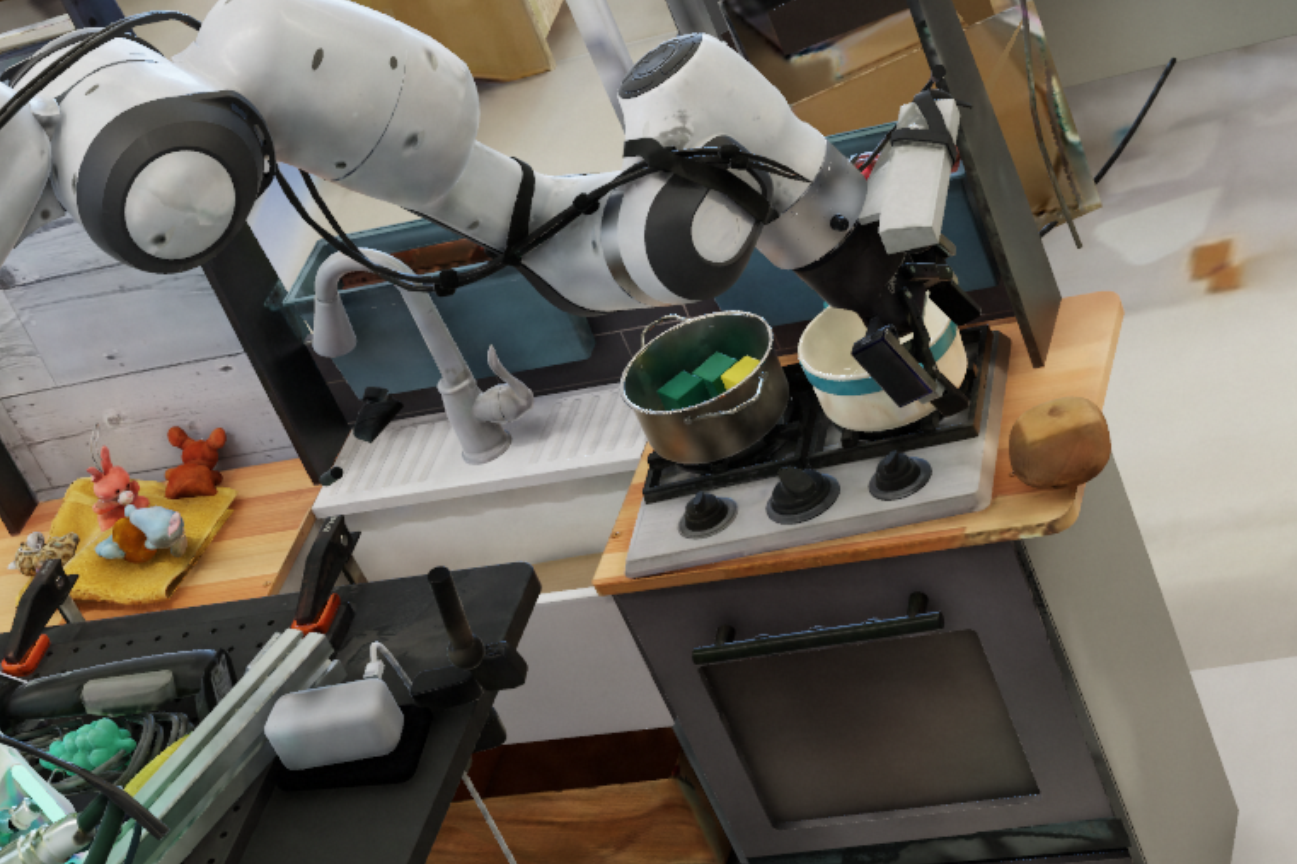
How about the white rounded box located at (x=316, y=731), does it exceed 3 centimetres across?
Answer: yep
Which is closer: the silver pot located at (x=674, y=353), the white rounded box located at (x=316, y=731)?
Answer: the white rounded box
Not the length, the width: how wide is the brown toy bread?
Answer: ~8 centimetres
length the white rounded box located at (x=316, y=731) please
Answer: ~9 centimetres
